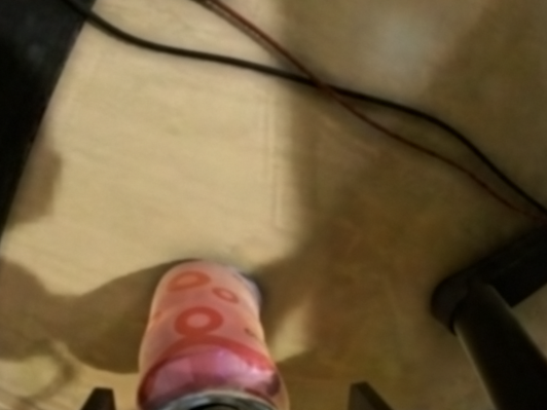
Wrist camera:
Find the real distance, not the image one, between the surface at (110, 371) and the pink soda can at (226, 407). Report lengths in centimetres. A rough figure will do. 16 centimetres
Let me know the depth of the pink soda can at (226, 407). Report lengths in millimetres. 132 millimetres
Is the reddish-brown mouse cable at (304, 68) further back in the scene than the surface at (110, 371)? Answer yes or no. No
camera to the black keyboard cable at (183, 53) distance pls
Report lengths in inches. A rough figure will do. 8 inches
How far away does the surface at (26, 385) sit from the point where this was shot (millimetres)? 243 millimetres
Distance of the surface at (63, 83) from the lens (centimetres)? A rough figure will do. 20 centimetres
